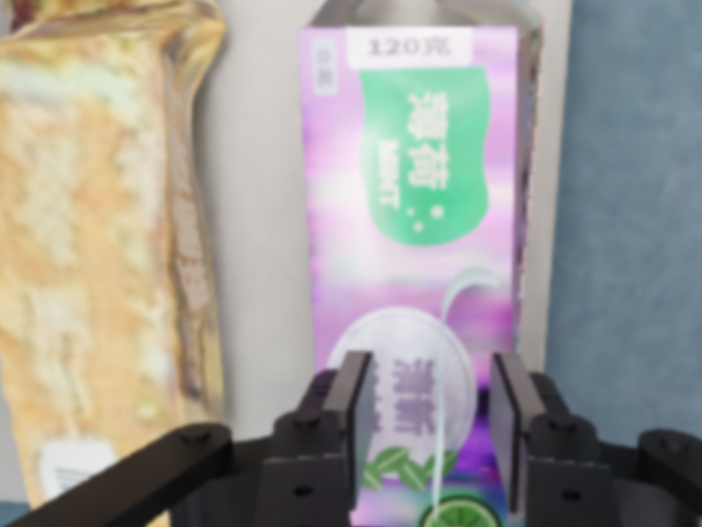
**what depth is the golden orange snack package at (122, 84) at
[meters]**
around 0.165 m

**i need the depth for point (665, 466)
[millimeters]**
around 94 mm

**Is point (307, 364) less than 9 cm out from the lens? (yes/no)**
no

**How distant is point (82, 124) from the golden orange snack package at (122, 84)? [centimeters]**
around 1.5 cm

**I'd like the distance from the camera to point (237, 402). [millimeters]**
around 223 mm

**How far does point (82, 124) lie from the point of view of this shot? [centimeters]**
around 16.7 cm

